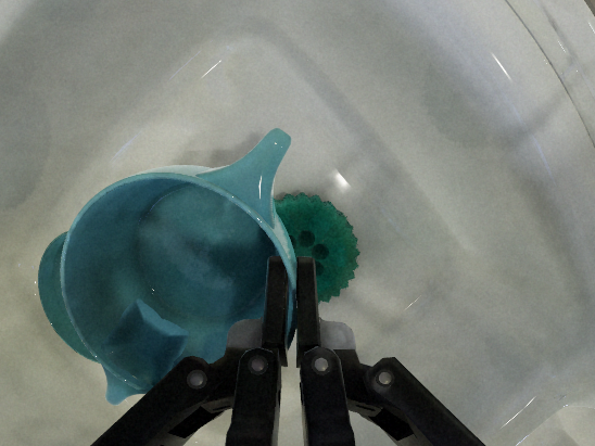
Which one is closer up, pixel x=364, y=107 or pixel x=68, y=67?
Pixel x=68, y=67.
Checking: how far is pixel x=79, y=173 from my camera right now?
277 millimeters.
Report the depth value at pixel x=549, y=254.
139 millimeters.
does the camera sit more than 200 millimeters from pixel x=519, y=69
No.
